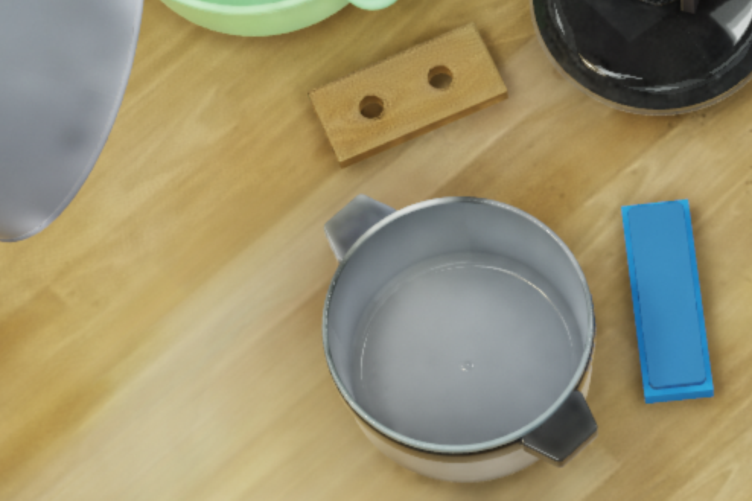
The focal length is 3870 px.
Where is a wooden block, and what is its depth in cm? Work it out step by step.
Pixel: (405, 72)
Edge pixels: (322, 130), (491, 59)
Span in pixels = sqrt((491 - 322)^2 + (130 - 59)^2) = 183 px
True span: about 8.9 cm
Distance from the camera = focal length * true span / span in pixels = 3870 * 8.9 / 183 = 188.2 cm
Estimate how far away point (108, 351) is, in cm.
185.8
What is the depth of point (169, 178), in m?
1.894
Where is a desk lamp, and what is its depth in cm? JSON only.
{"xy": [31, 29], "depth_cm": 142.4}
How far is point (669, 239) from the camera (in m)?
1.824
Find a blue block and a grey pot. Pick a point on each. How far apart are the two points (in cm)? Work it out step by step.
Blue block: pixel (664, 277), depth: about 181.6 cm
Grey pot: pixel (472, 279), depth: about 184.2 cm
Offset across the image: about 8.8 cm
Depth offset = 184.2 - 181.6 = 2.6 cm
Distance = sqrt(offset across the image^2 + depth offset^2) = sqrt(8.8^2 + 2.6^2) = 9.2 cm
